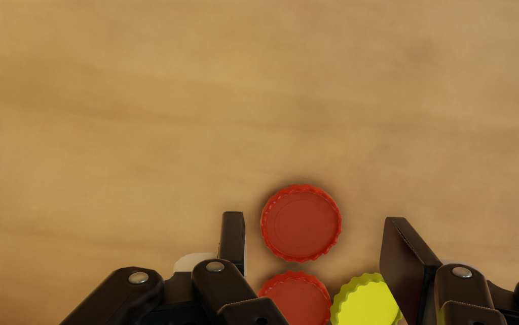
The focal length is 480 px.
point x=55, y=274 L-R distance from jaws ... left by 10 cm
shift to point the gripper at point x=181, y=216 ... left by 5 cm and up by 0 cm
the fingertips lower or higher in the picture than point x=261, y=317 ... higher
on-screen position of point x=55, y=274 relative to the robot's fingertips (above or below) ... below
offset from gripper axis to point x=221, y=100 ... left by 3 cm and up by 5 cm
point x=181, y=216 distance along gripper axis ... 2 cm
